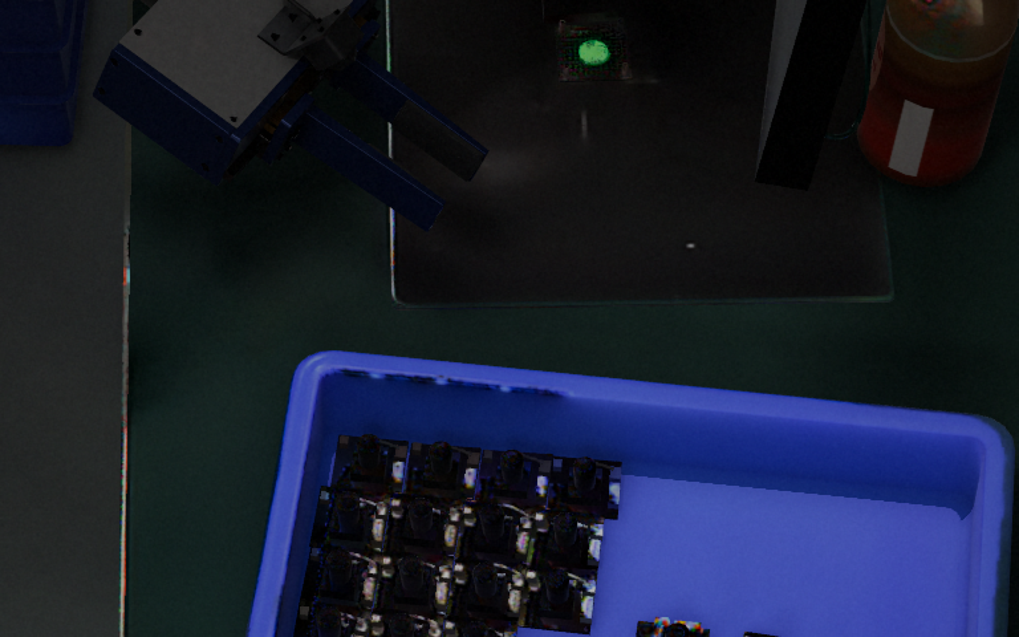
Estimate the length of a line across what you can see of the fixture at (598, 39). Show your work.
True size ≈ 4.2 cm
Opposite edges: (556, 41), (628, 38)
Size in the image = √((628 - 556)² + (41 - 38)²) = 72 px
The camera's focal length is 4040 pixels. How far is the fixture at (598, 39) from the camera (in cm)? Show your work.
Distance = focal length · true size / size in the image = 4040 · 4.2 / 72 = 235.7 cm
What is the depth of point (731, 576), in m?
2.12
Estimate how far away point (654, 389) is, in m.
2.12
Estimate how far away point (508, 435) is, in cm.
215.0
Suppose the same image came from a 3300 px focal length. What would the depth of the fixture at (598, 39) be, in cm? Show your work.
Distance = focal length · true size / size in the image = 3300 · 4.2 / 72 = 192.5 cm
